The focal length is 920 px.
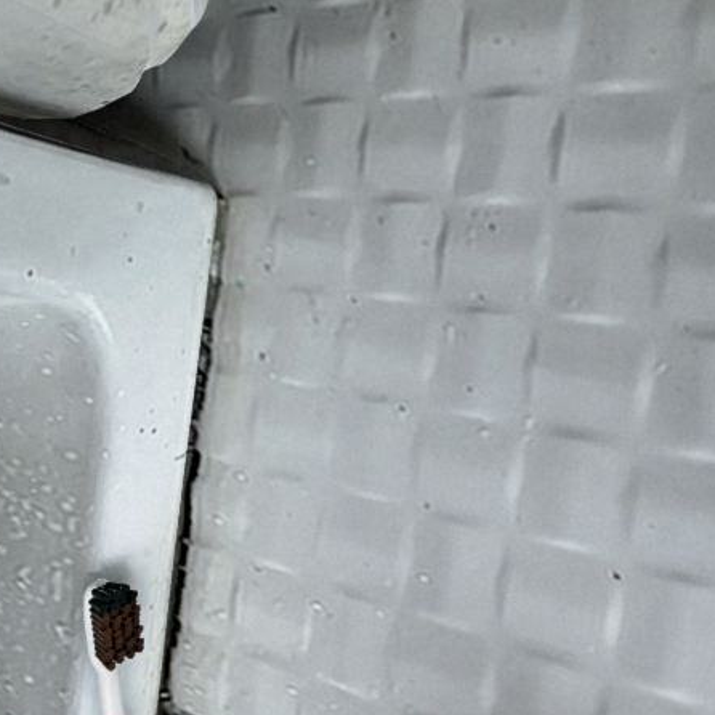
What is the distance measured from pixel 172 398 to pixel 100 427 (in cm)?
3.1

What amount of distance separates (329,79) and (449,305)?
10.1cm

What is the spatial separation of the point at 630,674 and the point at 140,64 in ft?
0.793

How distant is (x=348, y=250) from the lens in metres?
0.334

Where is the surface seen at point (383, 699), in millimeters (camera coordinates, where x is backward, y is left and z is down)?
(-319, -9, 120)

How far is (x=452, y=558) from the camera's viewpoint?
305 mm

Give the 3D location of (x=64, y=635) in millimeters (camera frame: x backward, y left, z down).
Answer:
(-348, 109, 104)

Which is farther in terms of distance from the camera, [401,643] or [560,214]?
[401,643]

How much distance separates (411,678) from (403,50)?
219 millimetres

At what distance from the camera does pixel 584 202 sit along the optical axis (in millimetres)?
281

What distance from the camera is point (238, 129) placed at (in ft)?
1.208

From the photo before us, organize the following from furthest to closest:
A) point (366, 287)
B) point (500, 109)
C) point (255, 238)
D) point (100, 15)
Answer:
point (255, 238) → point (366, 287) → point (500, 109) → point (100, 15)

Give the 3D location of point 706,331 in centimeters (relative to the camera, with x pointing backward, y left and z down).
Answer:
(-25.7, -10.0, -0.8)

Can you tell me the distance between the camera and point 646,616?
0.265 metres

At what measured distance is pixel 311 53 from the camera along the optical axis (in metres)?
0.347

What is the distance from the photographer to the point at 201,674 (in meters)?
0.372

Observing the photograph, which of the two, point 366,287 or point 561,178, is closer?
point 561,178

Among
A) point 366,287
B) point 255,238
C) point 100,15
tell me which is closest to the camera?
point 100,15

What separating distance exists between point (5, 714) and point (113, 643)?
6.9 cm

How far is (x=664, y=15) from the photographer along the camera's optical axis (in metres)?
0.268

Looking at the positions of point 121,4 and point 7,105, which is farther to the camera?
point 7,105

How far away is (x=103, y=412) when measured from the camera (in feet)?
1.122

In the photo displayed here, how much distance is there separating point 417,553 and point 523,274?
0.334 ft
